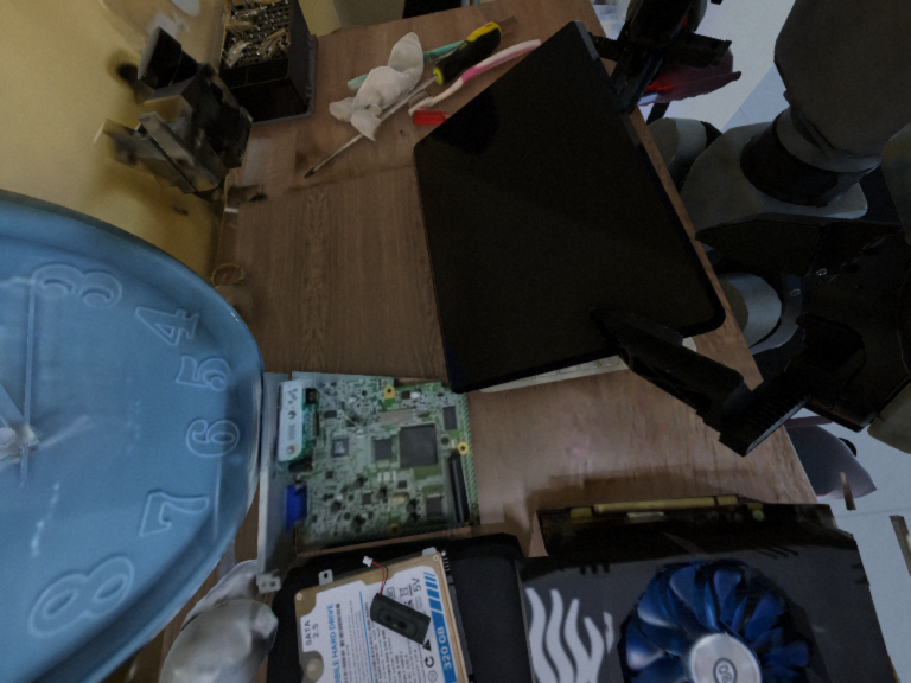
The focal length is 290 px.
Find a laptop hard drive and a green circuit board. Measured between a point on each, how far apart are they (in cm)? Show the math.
Laptop hard drive: pixel (331, 642), depth ≈ 17.2 cm
Green circuit board: pixel (333, 449), depth ≈ 23.6 cm
Offset across the image ≈ 9.5 cm
Depth offset = 23.6 − 17.2 = 6.4 cm
Total distance = √(offset across the image² + depth offset²) = √(9.5² + 6.4²) = 11.5 cm
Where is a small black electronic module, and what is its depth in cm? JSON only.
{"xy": [401, 620], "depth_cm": 16.7}
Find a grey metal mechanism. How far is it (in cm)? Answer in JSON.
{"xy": [203, 113], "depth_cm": 26.2}
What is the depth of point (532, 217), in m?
0.206
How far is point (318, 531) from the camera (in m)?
0.222
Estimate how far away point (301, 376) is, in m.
0.256
